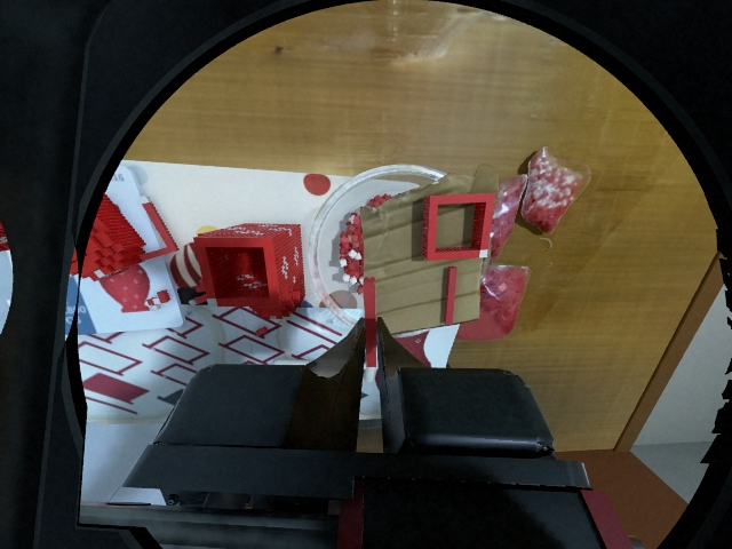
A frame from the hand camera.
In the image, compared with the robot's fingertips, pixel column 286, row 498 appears lower.
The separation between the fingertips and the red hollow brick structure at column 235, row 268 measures 16 centimeters.
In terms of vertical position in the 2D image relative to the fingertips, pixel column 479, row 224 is further up.
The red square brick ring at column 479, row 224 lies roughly 13 centimeters from the fingertips.
